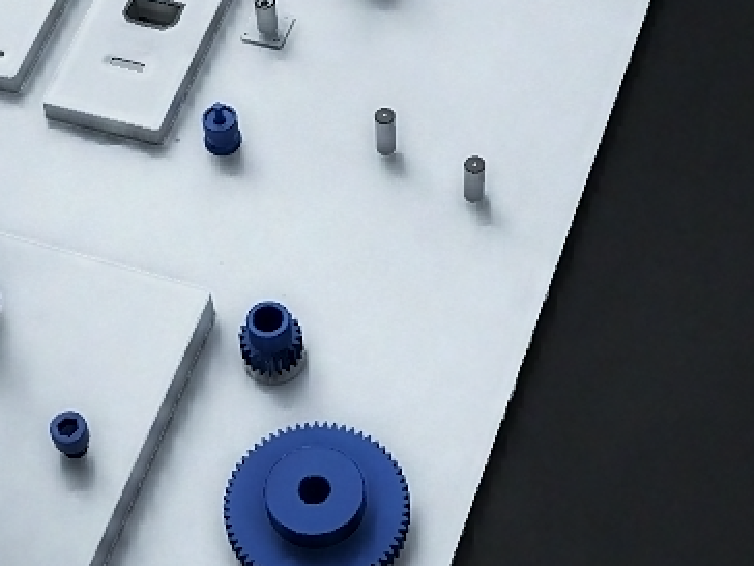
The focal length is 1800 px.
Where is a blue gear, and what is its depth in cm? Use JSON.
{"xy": [266, 332], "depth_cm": 63.1}
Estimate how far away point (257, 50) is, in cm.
71.7
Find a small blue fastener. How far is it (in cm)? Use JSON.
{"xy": [73, 426], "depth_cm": 61.9}
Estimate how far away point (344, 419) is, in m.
0.64
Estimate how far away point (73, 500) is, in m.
0.62
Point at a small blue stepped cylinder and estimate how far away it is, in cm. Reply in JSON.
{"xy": [214, 127], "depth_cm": 68.5}
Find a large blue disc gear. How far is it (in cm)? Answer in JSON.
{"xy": [305, 535], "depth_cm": 59.4}
